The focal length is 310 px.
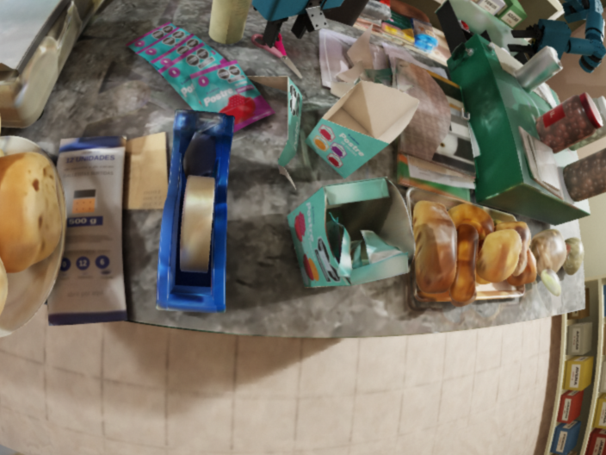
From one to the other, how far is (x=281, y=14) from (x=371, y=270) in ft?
1.088

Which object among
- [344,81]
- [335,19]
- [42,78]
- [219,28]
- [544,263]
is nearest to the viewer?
[42,78]

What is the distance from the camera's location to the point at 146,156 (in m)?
0.367

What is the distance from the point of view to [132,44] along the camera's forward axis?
1.273 feet

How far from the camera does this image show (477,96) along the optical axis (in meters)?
0.528

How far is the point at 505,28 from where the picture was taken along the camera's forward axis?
646 millimetres

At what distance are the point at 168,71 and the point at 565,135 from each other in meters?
0.718

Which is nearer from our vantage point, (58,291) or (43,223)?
(43,223)

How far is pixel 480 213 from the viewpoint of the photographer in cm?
48.0

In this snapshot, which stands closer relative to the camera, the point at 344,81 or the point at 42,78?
the point at 42,78

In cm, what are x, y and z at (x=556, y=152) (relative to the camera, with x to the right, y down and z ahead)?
(53.6, -15.2, 48.4)

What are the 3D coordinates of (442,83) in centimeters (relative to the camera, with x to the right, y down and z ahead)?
(29.9, -30.1, 55.9)

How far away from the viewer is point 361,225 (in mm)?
402

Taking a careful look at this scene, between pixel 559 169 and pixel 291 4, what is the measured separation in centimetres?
62.0

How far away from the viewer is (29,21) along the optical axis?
0.231 metres

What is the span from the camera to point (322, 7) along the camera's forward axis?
1.159ft

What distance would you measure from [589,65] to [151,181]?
112.8cm
